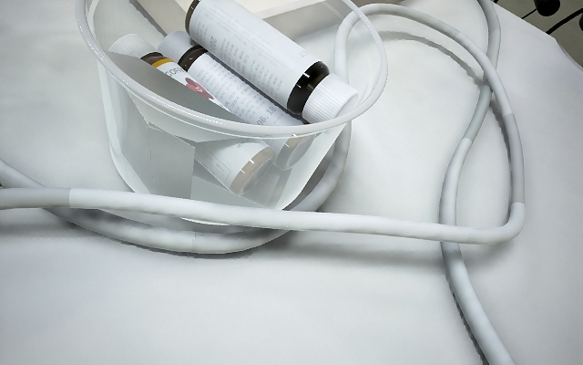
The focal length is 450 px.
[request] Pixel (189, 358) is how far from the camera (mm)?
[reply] 161 mm.
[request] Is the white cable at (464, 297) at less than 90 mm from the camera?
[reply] No.
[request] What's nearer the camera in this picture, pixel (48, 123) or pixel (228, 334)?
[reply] Pixel (228, 334).
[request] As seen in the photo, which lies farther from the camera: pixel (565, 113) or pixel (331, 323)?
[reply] Pixel (565, 113).
